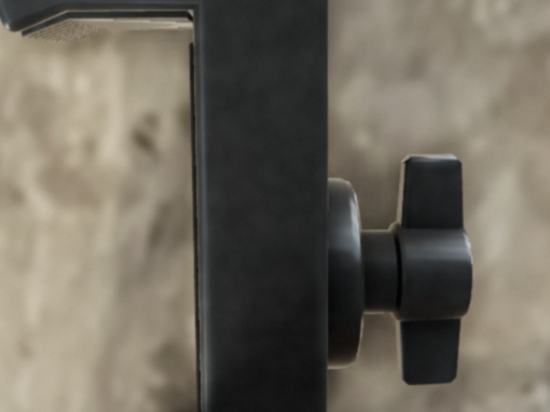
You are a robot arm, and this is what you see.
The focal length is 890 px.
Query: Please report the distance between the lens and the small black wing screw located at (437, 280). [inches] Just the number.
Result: 4.0
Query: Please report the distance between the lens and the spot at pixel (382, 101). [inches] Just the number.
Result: 4.7
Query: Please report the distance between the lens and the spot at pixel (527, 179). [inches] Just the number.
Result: 4.8
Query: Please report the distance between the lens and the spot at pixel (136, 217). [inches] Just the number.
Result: 4.7
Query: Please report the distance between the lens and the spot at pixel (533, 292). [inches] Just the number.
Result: 4.9
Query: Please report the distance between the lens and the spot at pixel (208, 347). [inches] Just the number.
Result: 3.6
